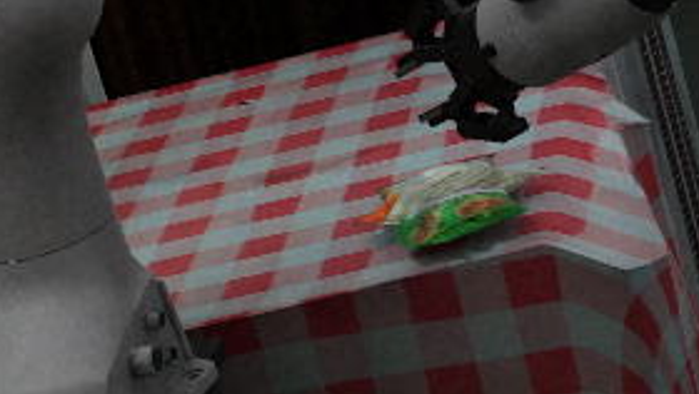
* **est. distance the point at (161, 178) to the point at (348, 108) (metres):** 0.18
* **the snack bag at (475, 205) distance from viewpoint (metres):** 2.73
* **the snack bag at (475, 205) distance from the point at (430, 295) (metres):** 0.08
